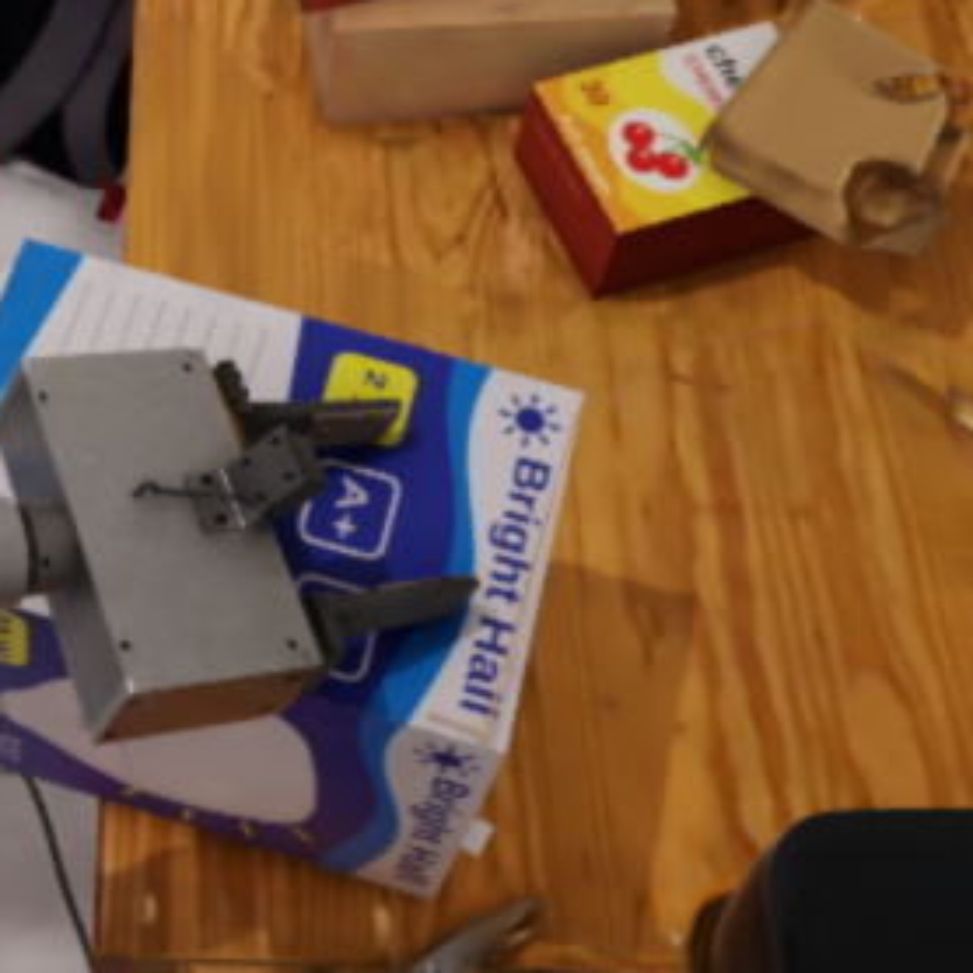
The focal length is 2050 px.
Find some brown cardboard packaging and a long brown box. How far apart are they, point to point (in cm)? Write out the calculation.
Brown cardboard packaging: pixel (820, 169), depth ≈ 110.8 cm
Long brown box: pixel (607, 8), depth ≈ 118.0 cm
Offset in the image plane ≈ 13.9 cm
Depth offset = 118.0 − 110.8 = 7.2 cm
Straight-line distance = √(offset in the image plane² + depth offset²) = √(13.9² + 7.2²) = 15.7 cm
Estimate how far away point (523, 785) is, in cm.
101.1
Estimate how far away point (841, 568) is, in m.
1.08
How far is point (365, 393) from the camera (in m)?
0.92
